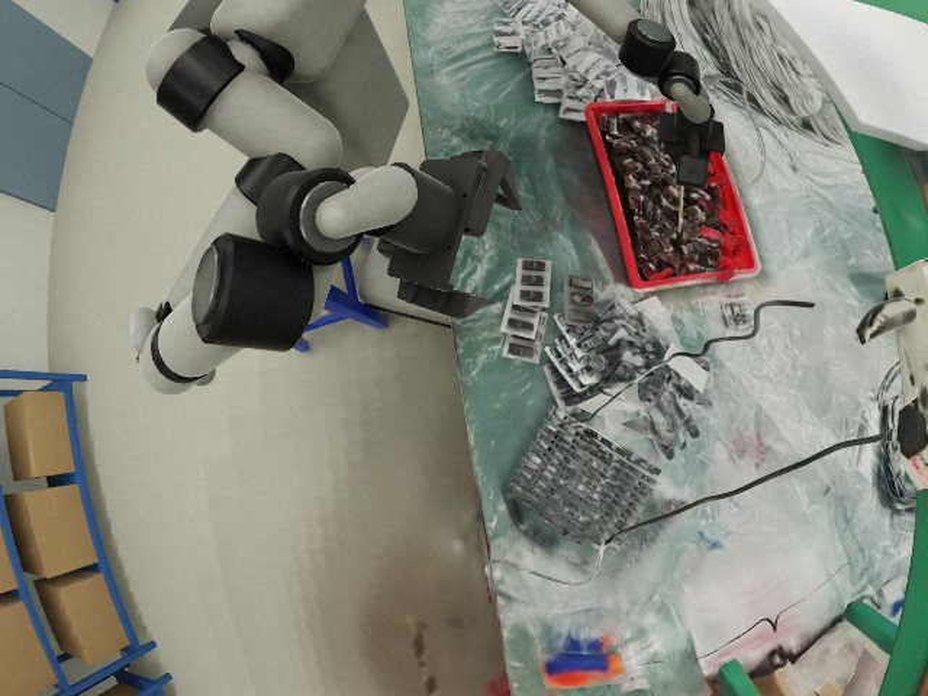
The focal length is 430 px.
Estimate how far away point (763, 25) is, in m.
0.573
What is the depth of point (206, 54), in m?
0.288
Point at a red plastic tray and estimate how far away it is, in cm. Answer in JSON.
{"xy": [598, 110], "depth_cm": 68.7}
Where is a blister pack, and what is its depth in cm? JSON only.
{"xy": [514, 344], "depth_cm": 71.5}
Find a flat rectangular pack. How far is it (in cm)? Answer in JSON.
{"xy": [573, 312], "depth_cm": 67.0}
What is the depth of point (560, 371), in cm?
67.4
